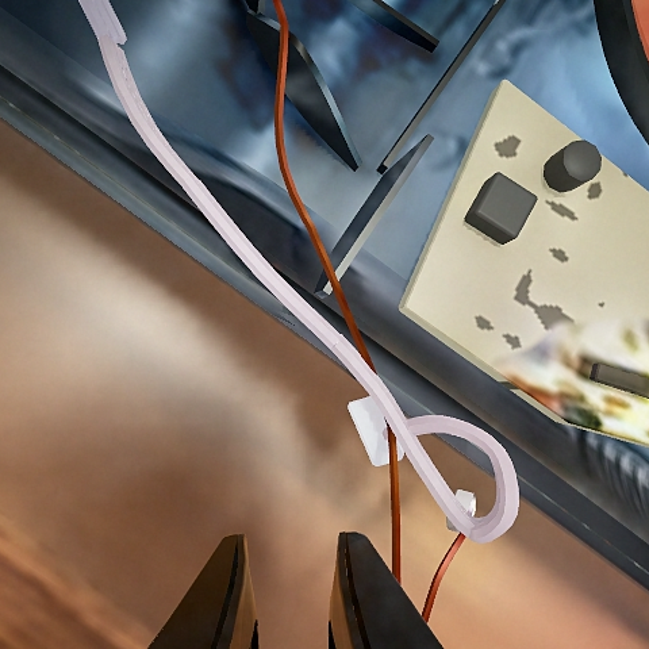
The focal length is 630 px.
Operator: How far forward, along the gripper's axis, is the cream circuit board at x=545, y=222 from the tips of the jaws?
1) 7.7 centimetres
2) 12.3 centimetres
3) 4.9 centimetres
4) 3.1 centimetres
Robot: 1
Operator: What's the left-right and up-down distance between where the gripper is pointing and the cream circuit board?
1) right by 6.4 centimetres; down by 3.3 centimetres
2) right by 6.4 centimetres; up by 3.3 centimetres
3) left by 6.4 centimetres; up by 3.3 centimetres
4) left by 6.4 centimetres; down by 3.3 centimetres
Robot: 2
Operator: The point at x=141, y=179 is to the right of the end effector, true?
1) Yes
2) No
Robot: 2
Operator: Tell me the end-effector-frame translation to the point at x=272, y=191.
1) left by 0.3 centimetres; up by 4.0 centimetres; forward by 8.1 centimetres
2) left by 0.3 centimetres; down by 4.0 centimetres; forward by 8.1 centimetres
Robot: 1
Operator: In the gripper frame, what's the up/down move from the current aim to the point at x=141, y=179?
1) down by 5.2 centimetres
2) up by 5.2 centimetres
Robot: 2
